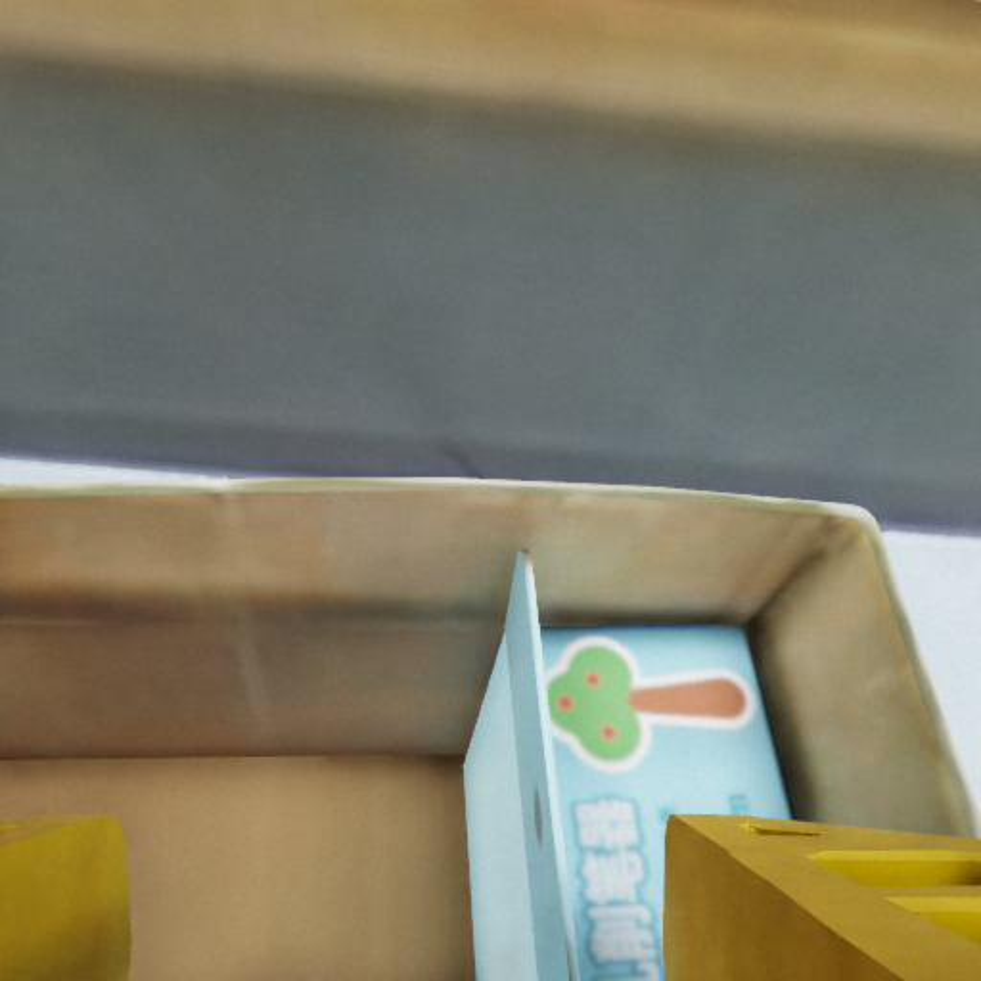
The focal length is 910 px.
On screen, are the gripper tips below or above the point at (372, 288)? Below.
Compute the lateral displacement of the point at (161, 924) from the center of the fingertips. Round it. 4 cm left.
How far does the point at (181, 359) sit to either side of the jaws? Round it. 5 cm left.
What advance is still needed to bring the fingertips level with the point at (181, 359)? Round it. Around 10 cm.
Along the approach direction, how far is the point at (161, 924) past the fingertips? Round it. Around 7 cm.
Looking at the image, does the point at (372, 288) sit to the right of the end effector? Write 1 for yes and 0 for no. 0
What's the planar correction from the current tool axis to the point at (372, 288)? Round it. 1 cm left, 5 cm up.
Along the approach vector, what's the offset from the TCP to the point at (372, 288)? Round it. Around 9 cm.
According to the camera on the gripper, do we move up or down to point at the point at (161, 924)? Down.
